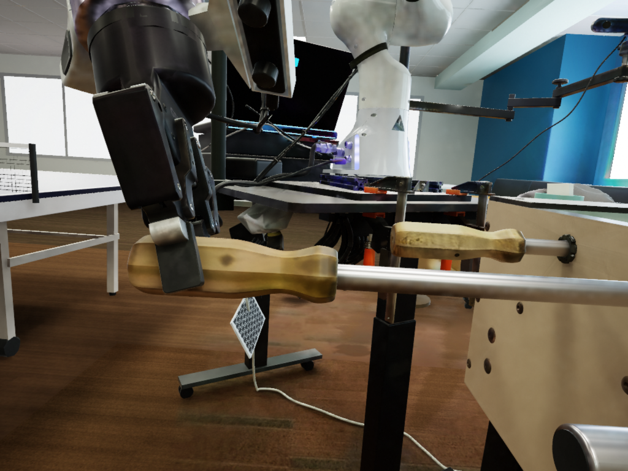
Input: Tell me the distance between the camera and the patterned board @ (242, 329).
Output: about 1078 millimetres
Input: Tell me the distance between the camera and the foosball rod @ (474, 241).
Output: about 370 millimetres
Input: Tell me the distance between the camera and the spot at (495, 310).
Output: about 527 millimetres
Input: Tell me the distance between the camera and the spot at (245, 55).
Output: about 297 millimetres
